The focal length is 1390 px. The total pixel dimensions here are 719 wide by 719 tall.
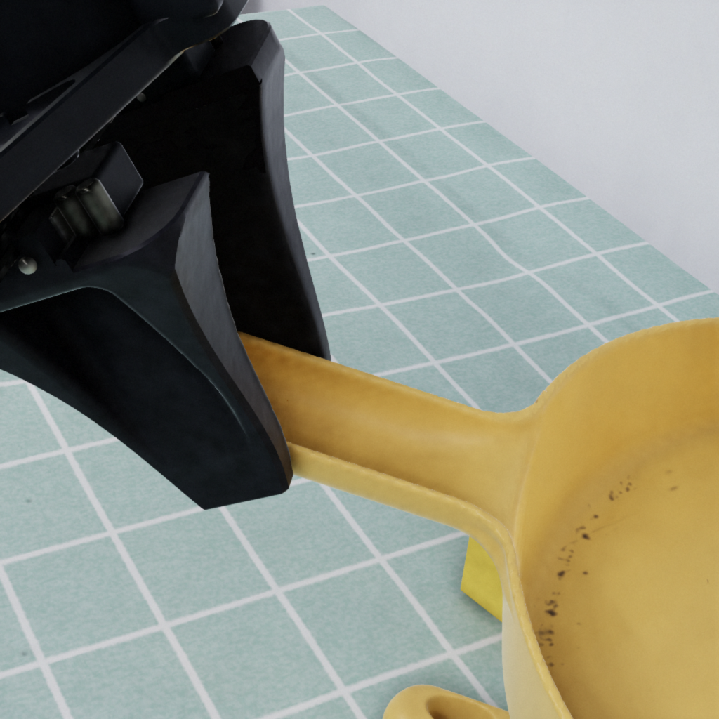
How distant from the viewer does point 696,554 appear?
12.80 inches

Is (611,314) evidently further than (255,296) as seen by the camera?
Yes

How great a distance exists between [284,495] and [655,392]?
189 millimetres

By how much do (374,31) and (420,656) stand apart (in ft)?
1.662

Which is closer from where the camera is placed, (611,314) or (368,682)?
(368,682)

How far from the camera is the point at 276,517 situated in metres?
0.486

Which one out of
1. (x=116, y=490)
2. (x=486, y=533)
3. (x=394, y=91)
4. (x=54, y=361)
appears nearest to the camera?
(x=54, y=361)

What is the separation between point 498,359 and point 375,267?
0.085m

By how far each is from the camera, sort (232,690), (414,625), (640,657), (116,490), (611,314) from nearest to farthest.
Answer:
(640,657) → (232,690) → (414,625) → (116,490) → (611,314)

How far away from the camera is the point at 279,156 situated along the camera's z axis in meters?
0.278

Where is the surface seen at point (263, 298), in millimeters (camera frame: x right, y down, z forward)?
(-20, -13, 288)

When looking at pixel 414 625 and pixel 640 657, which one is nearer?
pixel 640 657

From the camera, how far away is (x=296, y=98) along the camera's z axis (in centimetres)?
77.7

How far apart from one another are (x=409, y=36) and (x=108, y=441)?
39.5 centimetres

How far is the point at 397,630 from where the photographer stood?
446 mm

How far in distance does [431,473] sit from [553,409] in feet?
0.112

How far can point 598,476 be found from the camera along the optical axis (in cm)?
34.0

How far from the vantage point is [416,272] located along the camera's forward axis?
2.073 ft

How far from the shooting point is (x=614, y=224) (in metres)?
0.681

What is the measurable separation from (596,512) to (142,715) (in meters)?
0.157

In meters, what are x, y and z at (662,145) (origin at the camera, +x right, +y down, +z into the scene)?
(0.141, -0.099, 0.645)

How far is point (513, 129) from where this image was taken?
0.746 m

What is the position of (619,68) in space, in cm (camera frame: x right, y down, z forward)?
(12.4, -13.8, 65.9)
